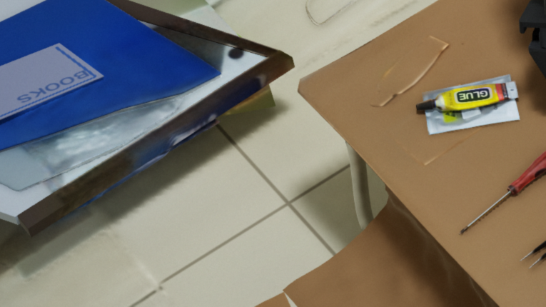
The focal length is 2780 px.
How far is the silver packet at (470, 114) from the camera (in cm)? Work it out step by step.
Actual size ≈ 10.0 cm
Endpoints: (426, 122), (517, 107)
Apparent size = √((517 - 426)² + (122 - 107)²) = 92 px
Distance from the camera = focal length × actual size / apparent size = 2780 × 10.0 / 92 = 302.2 cm
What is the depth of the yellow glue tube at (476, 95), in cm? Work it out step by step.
Actual size ≈ 9.4 cm
Endpoints: (432, 103), (517, 89)
Apparent size = √((517 - 432)² + (103 - 89)²) = 86 px
Distance from the camera = focal length × actual size / apparent size = 2780 × 9.4 / 86 = 303.9 cm
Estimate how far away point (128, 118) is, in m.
3.326
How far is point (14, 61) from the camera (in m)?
3.402
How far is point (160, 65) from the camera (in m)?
3.359
